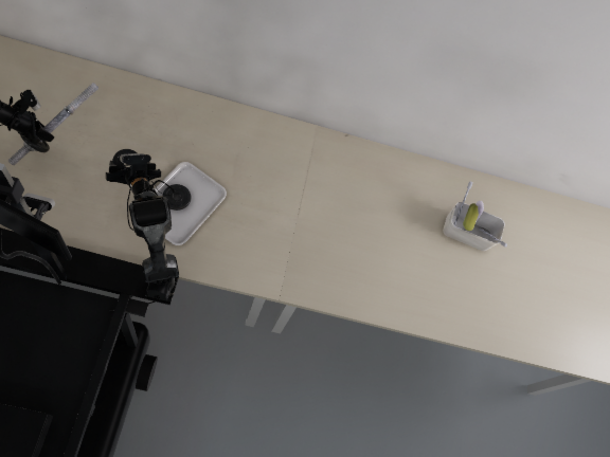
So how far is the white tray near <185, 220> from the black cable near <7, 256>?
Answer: 0.70 m
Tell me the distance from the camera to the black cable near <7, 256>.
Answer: 1.47 m
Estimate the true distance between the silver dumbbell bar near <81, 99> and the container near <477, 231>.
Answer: 1.41 m
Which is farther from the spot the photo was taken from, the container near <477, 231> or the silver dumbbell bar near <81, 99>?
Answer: the container
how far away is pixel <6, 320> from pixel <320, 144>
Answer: 1.17 m
